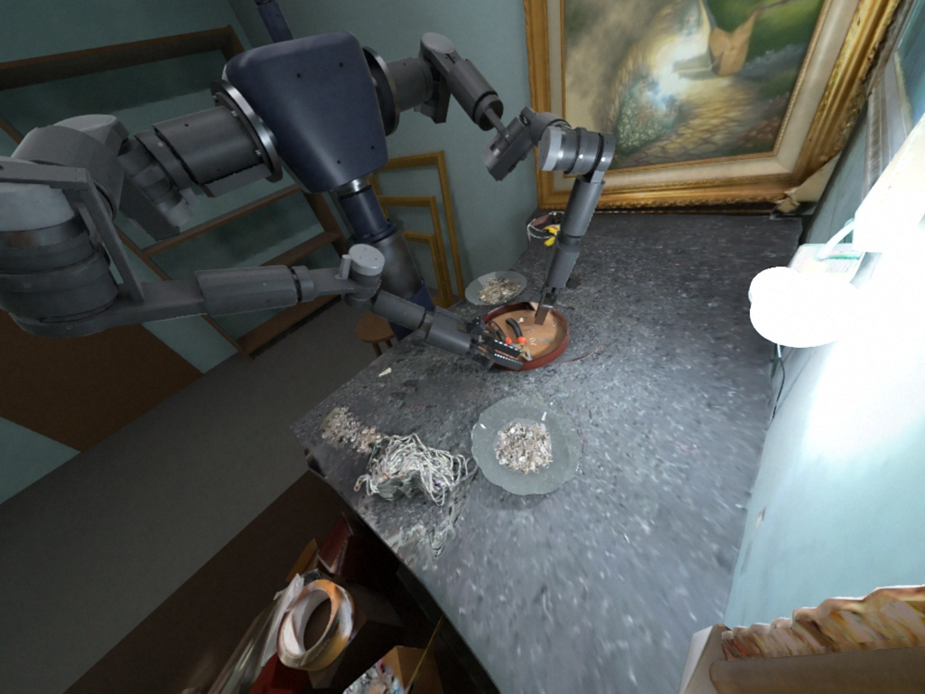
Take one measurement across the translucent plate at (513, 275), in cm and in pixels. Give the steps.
Real span: about 18.3 cm
Opposite edges: (467, 288), (525, 288)
Span in the image = 525 - 467 = 58 px
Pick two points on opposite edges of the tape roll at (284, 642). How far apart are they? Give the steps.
Real span: about 10.7 cm
Opposite edges: (284, 611), (346, 642)
Span in the image = sqrt((346 - 284)^2 + (642 - 611)^2) = 69 px
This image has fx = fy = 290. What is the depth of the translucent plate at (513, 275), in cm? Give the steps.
Depth = focal length * real span / span in the image = 290 * 18.3 / 58 = 91.5 cm
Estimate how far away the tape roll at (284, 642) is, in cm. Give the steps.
Depth = focal length * real span / span in the image = 290 * 10.7 / 69 = 45.0 cm
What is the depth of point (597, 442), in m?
0.496
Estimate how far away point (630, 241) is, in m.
0.911
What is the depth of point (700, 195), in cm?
89.5
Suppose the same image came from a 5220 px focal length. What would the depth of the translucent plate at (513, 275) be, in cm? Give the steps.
Depth = focal length * real span / span in the image = 5220 * 18.3 / 58 = 1647.0 cm
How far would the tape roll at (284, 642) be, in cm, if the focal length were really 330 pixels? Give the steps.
Depth = focal length * real span / span in the image = 330 * 10.7 / 69 = 51.2 cm
